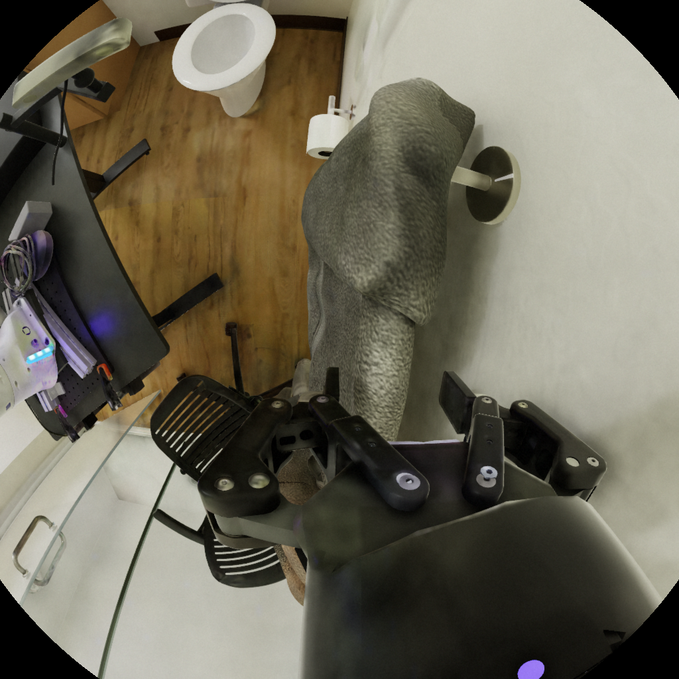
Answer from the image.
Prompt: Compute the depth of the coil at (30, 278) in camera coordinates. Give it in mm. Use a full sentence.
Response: Measured from the camera, the coil at (30, 278) is 344 mm away.

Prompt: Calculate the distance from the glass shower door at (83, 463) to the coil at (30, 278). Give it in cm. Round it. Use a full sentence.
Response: The straight-line distance between the glass shower door at (83, 463) and the coil at (30, 278) is 87 cm.

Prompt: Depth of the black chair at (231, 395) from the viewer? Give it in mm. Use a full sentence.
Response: Relative to the camera, the black chair at (231, 395) sits at a depth of 830 mm.

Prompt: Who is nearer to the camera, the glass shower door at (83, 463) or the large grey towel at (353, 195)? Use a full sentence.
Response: When the glass shower door at (83, 463) and the large grey towel at (353, 195) are compared by distance to the camera, the closer is the large grey towel.

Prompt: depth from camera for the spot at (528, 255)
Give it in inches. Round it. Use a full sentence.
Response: Relative to the camera, the spot at (528, 255) sits at a depth of 5 in.

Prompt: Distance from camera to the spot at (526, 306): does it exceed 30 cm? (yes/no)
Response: No

